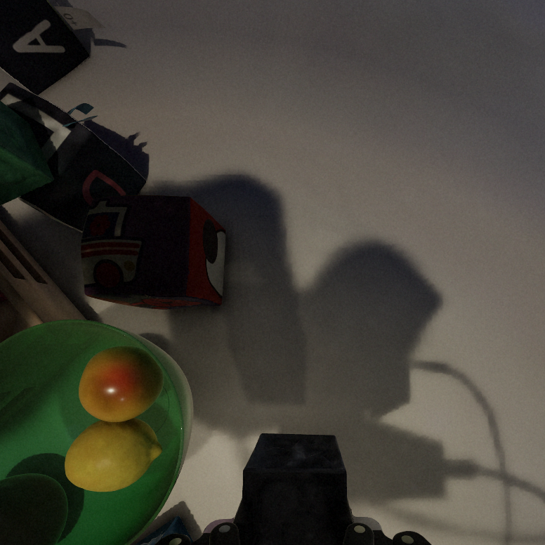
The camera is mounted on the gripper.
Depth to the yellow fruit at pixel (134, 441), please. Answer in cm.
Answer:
21.8
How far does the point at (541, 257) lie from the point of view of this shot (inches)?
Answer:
9.9
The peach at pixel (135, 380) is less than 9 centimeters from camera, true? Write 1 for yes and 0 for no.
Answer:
0
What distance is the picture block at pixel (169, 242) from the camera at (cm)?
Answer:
21.0
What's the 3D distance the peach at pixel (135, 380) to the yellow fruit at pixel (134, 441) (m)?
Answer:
0.048
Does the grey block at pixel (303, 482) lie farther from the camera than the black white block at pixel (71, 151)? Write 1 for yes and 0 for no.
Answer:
0
